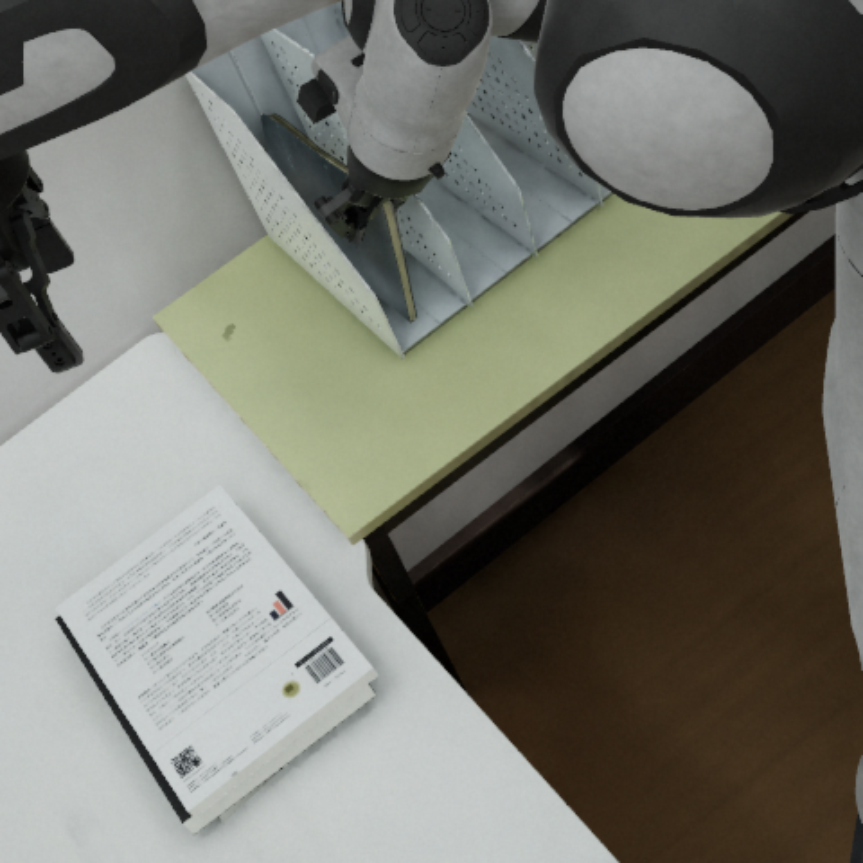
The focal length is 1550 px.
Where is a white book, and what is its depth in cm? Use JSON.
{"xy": [238, 680], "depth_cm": 125.9}
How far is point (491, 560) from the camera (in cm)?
215.7
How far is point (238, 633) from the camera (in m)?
1.287
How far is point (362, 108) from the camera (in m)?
1.198
